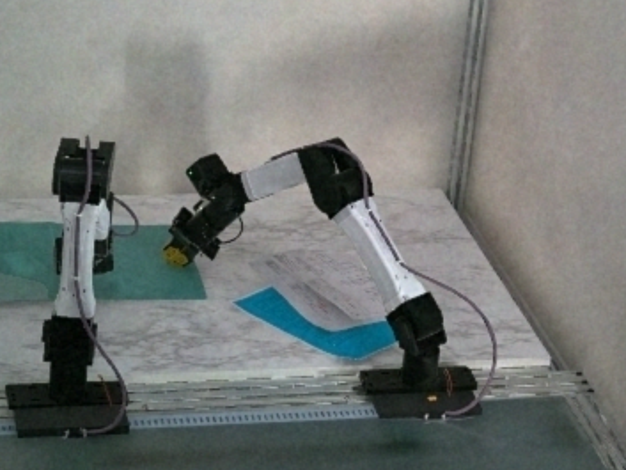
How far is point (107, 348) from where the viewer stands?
3.94 meters

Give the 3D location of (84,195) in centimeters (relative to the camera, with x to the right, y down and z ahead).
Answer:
(-36.7, -6.3, 361.7)

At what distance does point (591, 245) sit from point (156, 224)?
89.9 cm

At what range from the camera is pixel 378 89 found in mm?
4520

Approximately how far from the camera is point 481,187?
456.2 cm

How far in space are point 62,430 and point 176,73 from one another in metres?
0.98

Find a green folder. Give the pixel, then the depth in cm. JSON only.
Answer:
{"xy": [6, 265], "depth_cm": 417.5}

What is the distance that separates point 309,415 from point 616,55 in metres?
0.81

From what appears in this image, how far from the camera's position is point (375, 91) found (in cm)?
452.0

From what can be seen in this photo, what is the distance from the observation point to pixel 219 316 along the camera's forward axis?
4.08 metres

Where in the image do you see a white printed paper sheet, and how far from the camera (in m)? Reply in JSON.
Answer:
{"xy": [318, 270], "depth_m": 4.271}

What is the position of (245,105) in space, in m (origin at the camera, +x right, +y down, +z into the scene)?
(-0.134, -0.257, 4.468)

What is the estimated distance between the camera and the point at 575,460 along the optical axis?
373.9 centimetres

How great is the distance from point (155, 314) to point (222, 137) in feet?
1.82

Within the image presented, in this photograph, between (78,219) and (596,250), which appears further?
(596,250)

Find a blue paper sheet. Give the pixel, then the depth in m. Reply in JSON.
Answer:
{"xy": [258, 304], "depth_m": 4.130}

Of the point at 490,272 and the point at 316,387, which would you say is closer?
the point at 316,387

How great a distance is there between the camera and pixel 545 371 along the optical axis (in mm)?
4005

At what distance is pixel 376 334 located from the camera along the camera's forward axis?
405.8 centimetres

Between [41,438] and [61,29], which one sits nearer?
[41,438]
